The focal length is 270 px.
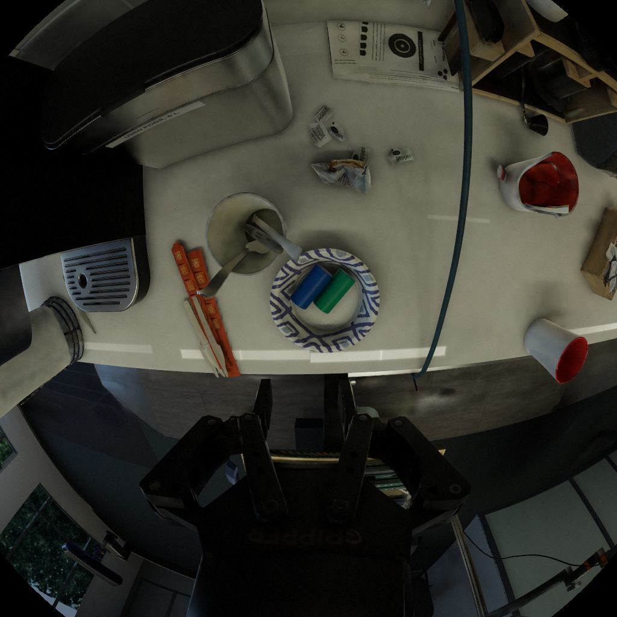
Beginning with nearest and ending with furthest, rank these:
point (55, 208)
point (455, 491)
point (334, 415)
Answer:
point (455, 491), point (55, 208), point (334, 415)

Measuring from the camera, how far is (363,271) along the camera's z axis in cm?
35.1

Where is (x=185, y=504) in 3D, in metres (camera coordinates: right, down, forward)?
(-0.049, 0.079, 0.081)

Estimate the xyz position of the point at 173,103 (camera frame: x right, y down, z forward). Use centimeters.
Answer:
(-11.9, -18.1, 16.9)

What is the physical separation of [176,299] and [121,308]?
101 mm

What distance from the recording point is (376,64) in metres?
0.276

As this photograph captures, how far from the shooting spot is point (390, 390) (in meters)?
1.457

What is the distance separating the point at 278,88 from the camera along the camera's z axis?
213mm

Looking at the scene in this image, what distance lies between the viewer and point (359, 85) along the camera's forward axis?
0.966 ft

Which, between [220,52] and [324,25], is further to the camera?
[324,25]

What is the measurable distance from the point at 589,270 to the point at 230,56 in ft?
2.143

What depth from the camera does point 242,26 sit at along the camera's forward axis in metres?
0.113

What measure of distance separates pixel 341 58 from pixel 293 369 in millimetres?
503

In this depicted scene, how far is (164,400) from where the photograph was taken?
1587 mm

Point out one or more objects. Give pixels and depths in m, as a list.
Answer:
- metallic box [204,77]: 0.145 m
- printed paper sheet [373,44]: 0.264 m
- drip tray [93,282]: 0.369 m

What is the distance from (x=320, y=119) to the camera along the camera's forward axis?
315 mm

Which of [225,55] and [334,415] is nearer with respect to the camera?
[225,55]

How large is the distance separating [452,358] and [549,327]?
8.04 inches
